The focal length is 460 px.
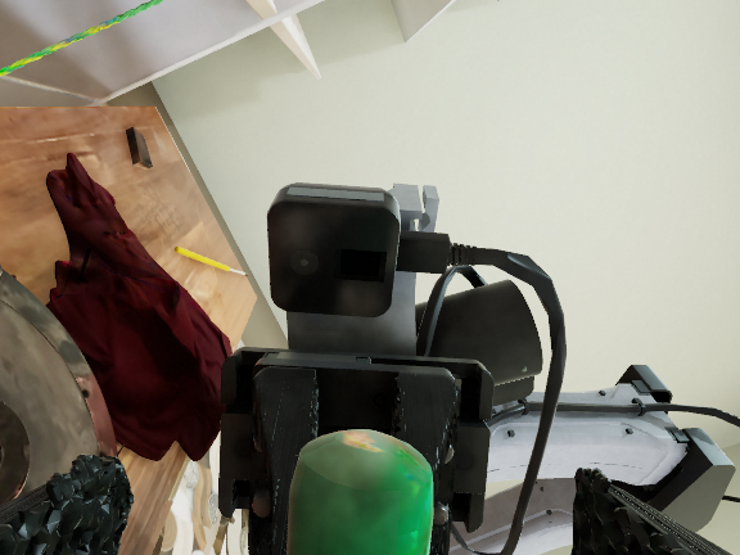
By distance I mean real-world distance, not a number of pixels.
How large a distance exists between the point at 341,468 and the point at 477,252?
99 mm

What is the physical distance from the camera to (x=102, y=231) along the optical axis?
0.424m

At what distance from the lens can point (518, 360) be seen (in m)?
0.244

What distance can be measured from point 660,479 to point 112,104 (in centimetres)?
184.3

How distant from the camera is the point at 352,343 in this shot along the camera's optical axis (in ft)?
0.614

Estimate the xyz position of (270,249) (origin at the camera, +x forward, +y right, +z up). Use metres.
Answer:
(0.148, -0.032, 0.009)

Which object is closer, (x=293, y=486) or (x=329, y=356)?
(x=293, y=486)

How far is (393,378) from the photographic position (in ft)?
0.524

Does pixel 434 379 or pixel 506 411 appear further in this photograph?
pixel 506 411

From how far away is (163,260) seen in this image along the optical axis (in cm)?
52.7

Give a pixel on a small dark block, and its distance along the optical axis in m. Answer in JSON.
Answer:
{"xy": [140, 159], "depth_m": 0.541}

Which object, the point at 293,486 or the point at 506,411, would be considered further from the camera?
the point at 506,411

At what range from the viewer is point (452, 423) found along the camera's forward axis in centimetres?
14.2

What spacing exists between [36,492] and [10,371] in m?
0.151

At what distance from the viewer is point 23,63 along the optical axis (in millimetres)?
308

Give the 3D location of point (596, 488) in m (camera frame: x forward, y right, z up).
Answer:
(0.084, 0.041, -0.038)

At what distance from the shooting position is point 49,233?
364 millimetres

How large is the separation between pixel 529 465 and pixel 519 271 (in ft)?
0.375
